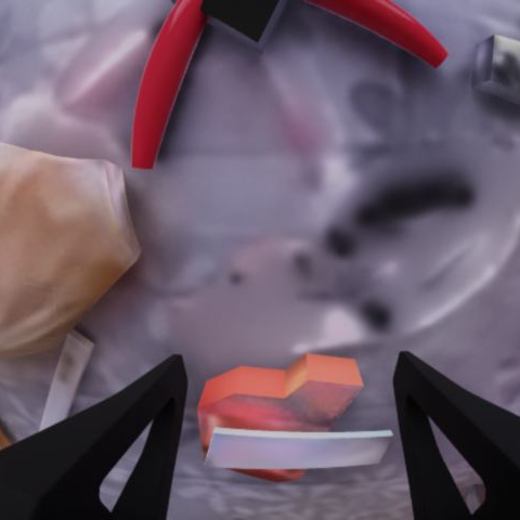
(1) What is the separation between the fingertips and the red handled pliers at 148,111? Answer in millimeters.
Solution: Something like 91 millimeters.
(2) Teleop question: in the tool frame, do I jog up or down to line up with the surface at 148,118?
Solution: The gripper should go up.
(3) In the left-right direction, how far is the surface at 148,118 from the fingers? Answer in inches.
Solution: Probably 1.6 inches to the left.
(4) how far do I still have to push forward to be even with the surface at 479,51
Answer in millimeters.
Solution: The surface at 479,51 is 27 millimeters ahead.
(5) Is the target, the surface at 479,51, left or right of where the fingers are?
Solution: For the surface at 479,51, it's right.
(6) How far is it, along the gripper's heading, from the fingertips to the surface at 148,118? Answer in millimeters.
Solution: Looks like 12 millimeters.
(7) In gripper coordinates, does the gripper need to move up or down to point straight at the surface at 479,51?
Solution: Shift up.
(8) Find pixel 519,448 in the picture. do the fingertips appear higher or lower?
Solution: In the picture, the fingertips appear higher than pixel 519,448.
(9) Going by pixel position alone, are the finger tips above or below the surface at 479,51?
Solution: In the picture, the finger tips are below the surface at 479,51.
